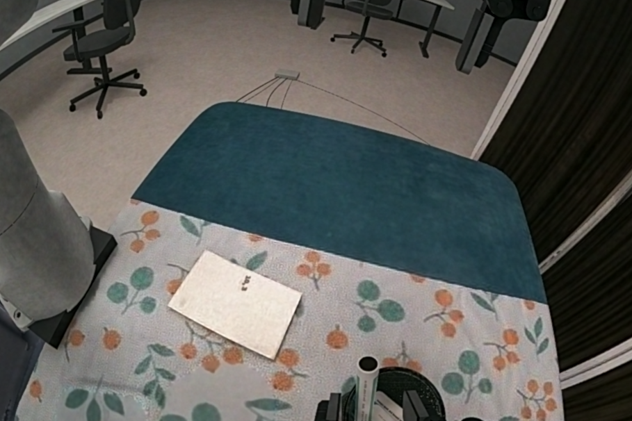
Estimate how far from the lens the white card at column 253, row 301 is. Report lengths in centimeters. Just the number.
35.7
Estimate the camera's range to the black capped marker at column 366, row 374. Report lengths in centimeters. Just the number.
20.3
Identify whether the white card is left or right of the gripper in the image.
left
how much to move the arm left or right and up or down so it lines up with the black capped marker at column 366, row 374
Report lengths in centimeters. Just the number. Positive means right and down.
(-0.3, -1.2)
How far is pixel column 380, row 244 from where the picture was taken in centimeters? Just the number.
45.7
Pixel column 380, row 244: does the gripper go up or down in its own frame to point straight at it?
up
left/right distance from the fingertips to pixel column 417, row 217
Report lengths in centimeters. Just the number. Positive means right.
9.9
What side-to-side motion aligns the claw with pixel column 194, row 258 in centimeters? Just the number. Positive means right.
-21.4
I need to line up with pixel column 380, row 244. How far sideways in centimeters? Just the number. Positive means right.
3.2
